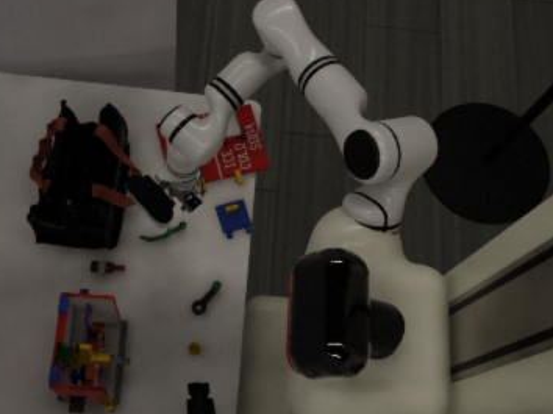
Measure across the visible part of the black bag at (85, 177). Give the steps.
Real size ≈ 24.7 cm
Edges: (80, 248), (89, 121)
Size in pixels = √((89 - 80)² + (248 - 121)²) = 127 px
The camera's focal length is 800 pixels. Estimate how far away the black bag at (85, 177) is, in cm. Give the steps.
Distance from the camera = focal length × real size / size in pixels = 800 × 24.7 / 127 = 155.6 cm
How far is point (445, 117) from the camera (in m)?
2.510
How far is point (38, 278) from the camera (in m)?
1.536
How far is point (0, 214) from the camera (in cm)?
158.1
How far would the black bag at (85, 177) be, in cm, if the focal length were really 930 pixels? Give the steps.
Distance from the camera = focal length × real size / size in pixels = 930 × 24.7 / 127 = 180.9 cm
